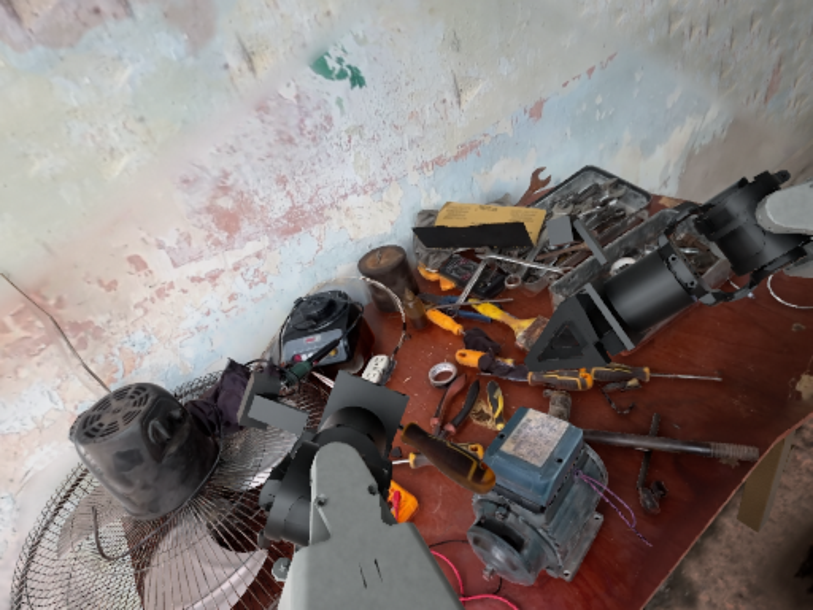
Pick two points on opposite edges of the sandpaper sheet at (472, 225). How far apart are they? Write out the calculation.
Actual size ≈ 21.0 cm
Edges: (428, 225), (541, 225)
Apparent size = 541 − 428 = 113 px
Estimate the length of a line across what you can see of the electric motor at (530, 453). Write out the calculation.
Actual size ≈ 9.2 cm
Edges: (510, 490), (552, 416)
Apparent size = √((552 − 510)² + (490 − 416)²) = 85 px
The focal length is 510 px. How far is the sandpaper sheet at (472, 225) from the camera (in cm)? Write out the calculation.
Depth = focal length × actual size / apparent size = 510 × 21.0 / 113 = 94.8 cm
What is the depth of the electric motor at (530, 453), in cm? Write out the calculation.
Depth = focal length × actual size / apparent size = 510 × 9.2 / 85 = 55.2 cm
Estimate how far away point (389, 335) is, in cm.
95.0
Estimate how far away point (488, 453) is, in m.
0.527
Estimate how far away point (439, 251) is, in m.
1.039
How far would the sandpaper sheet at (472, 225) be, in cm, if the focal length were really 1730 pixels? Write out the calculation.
Depth = focal length × actual size / apparent size = 1730 × 21.0 / 113 = 321.5 cm
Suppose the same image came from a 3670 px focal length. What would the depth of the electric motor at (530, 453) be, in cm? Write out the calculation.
Depth = focal length × actual size / apparent size = 3670 × 9.2 / 85 = 397.2 cm
